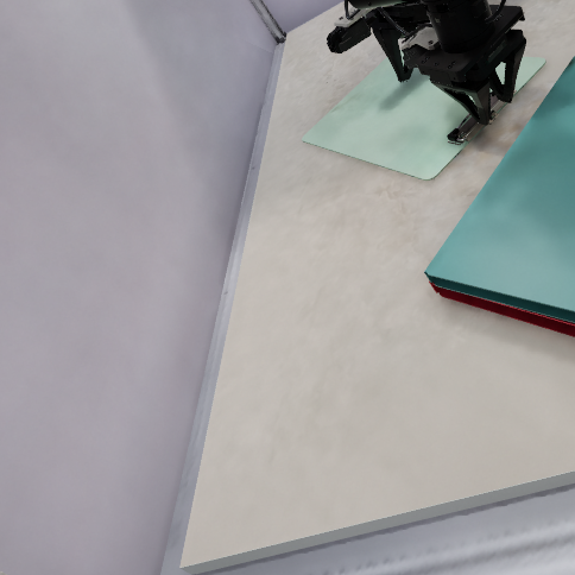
Question: Answer this for the image: the spot at 118,100 closer to the camera than the spot at 461,515? (yes/no)
Answer: no

Question: What's the camera depth reading for the spot at 459,225 in millimeters? Tell me briefly.
Answer: I'd say 540 millimetres.

Question: depth check: the spot at 19,336 beyond the spot at 523,564? (yes/no)
Answer: yes

Question: Estimate how far from the lens the spot at 231,335 is. Give it in millimeters. Tell me briefly.
Answer: The spot at 231,335 sits about 701 millimetres away.

Question: Along the viewing direction, how far away is the spot at 516,206 in millimeters? Tell me briefly.
Answer: 513 millimetres from the camera.

